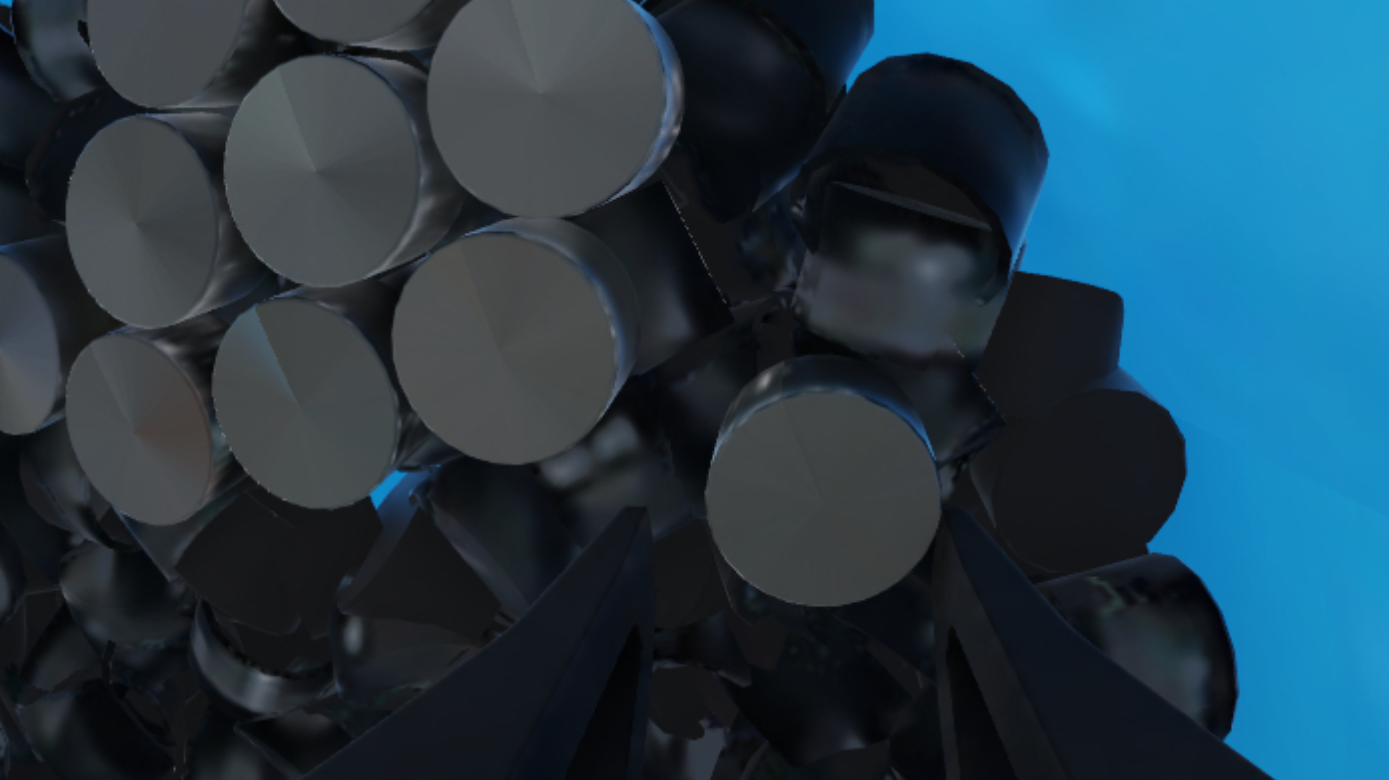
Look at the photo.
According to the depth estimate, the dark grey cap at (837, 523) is 4.4 inches from the camera.
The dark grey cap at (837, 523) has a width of 1.1 inches.
